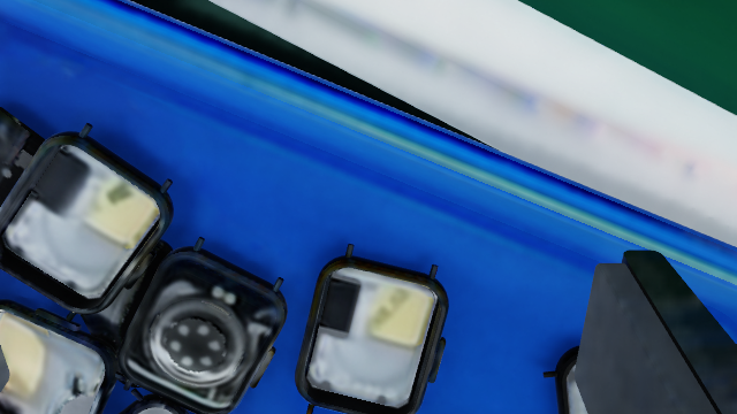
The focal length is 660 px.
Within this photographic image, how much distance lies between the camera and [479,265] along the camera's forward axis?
0.177m

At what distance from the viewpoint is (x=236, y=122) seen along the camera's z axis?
0.564 ft

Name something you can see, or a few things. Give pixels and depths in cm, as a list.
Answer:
- black housing [397, 343]: 17.9 cm
- shut housing [215, 323]: 16.8 cm
- open housing [95, 228]: 16.9 cm

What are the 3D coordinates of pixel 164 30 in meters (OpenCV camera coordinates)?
(-0.046, -0.040, 0.148)

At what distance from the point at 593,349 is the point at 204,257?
0.376 ft

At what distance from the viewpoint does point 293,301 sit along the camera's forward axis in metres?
0.181

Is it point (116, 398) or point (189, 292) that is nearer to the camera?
point (189, 292)

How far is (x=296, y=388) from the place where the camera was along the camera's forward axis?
0.608 ft

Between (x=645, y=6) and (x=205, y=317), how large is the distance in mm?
140

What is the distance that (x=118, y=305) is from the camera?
0.180 meters

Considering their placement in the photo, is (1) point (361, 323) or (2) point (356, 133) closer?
(2) point (356, 133)

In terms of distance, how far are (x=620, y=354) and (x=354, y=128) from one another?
95 millimetres

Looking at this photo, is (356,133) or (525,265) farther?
(525,265)

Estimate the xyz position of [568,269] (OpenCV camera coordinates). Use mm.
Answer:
(53, 17, 176)

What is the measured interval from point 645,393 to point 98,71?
0.156 meters

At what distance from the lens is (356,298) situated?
0.177 meters

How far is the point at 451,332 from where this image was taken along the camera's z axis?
180mm

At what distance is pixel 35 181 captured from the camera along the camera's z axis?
0.542ft
